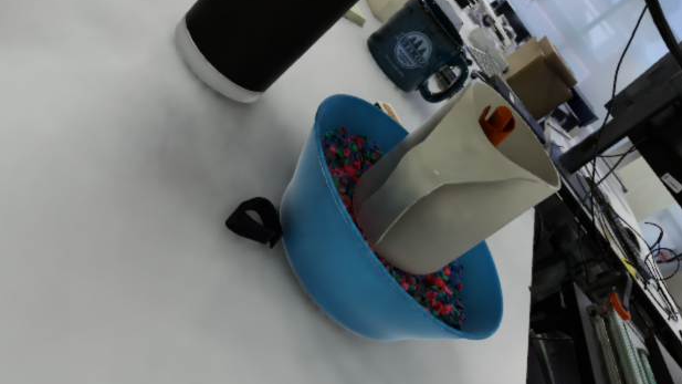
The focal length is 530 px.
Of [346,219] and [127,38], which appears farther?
[127,38]

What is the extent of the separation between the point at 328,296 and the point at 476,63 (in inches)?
46.92

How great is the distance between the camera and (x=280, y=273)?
303mm

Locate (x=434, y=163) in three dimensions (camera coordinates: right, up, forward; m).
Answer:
(0.046, 0.014, 0.254)

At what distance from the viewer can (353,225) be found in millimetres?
254

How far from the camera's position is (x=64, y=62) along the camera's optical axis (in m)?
0.275

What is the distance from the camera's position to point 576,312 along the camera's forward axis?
0.754 m

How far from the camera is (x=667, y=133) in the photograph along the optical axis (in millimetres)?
1348

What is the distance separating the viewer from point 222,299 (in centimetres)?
26.1

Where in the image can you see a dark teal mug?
(407, 31)

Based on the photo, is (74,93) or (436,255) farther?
(436,255)

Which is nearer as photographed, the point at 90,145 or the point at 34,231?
the point at 34,231

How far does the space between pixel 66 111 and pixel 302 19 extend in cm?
14.5

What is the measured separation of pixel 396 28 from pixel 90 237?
0.519 meters

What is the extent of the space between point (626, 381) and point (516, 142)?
1.553 ft

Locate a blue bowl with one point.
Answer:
(308, 238)

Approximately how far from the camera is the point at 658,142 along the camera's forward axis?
1380 millimetres

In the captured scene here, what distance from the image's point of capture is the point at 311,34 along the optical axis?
343mm

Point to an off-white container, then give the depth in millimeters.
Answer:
(463,198), 280 millimeters

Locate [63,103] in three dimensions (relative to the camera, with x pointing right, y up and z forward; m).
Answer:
(-0.131, 0.042, 0.259)
